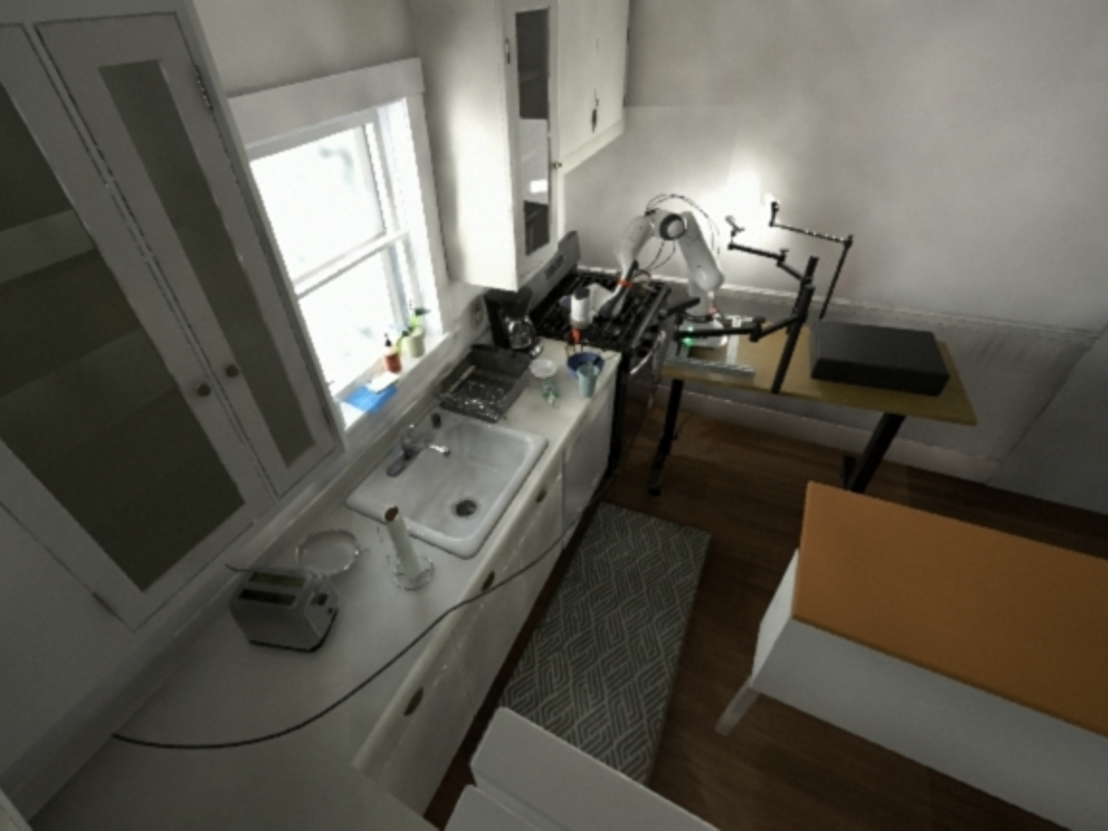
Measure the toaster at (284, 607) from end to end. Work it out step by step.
Actual size ≈ 29.8 cm
Edges: (229, 599), (336, 616)
Size in pixels = √((336 − 229)² + (616 − 599)²) = 108 px
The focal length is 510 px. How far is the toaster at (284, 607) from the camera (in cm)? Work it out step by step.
Distance = focal length × actual size ÷ size in pixels = 510 × 29.8 ÷ 108 = 140.7 cm
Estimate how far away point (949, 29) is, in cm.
190.0
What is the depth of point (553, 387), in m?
2.21
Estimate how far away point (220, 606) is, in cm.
152.8
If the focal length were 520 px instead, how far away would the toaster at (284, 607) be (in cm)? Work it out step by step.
Distance = focal length × actual size ÷ size in pixels = 520 × 29.8 ÷ 108 = 143.5 cm
